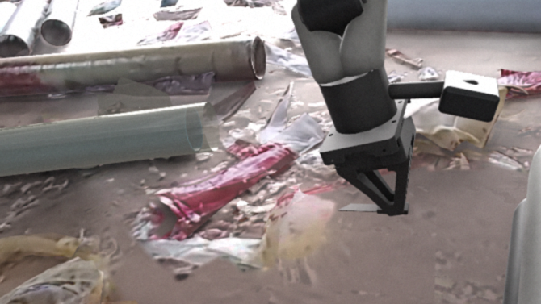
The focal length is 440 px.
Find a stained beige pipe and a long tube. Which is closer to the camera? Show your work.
Stained beige pipe: pixel (104, 64), depth ≈ 100.7 cm
Long tube: pixel (136, 132), depth ≈ 70.4 cm
Compare the depths: 70.4 < 100.7
Closer: long tube
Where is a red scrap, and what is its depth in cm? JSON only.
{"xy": [186, 206], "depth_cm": 61.3}
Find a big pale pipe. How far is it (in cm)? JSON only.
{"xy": [523, 16], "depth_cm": 92.4}
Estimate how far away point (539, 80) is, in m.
0.758
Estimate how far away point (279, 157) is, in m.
0.698
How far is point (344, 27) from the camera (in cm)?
36.3
